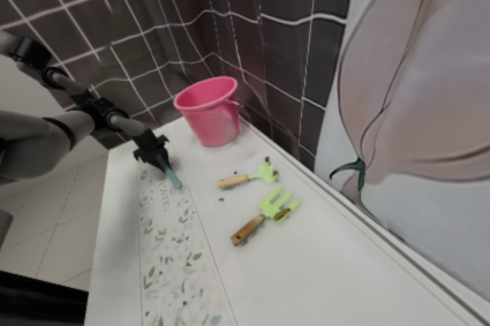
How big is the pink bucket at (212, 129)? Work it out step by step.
Physical span ≈ 24.3 cm
Opposite edges: (200, 81), (230, 142)
Span in the image = √((230 − 200)² + (142 − 81)²) = 68 px
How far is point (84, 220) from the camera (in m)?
1.553
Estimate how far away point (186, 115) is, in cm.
52.5
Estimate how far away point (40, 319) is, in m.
0.455
